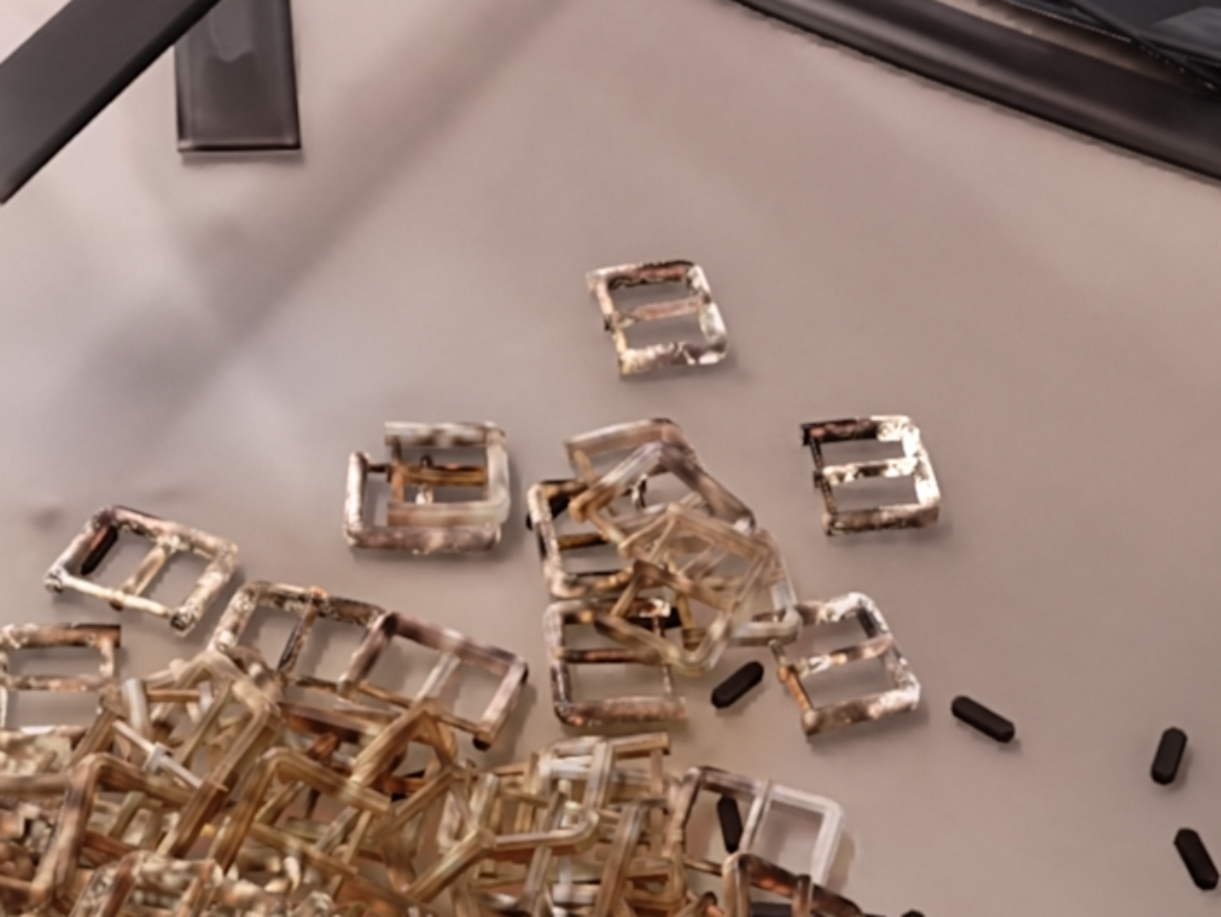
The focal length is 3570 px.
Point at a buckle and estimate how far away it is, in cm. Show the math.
Location: (924, 516)
Opposite edges: (812, 480), (930, 469)
Size in the image = √((930 − 812)² + (480 − 469)²) = 119 px
Physical size ≈ 1.8 cm
Depth = focal length × physical size / size in the image = 3570 × 1.8 / 119 = 54.0 cm
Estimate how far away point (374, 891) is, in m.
0.483
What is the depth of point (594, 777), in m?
0.494
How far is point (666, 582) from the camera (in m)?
0.527
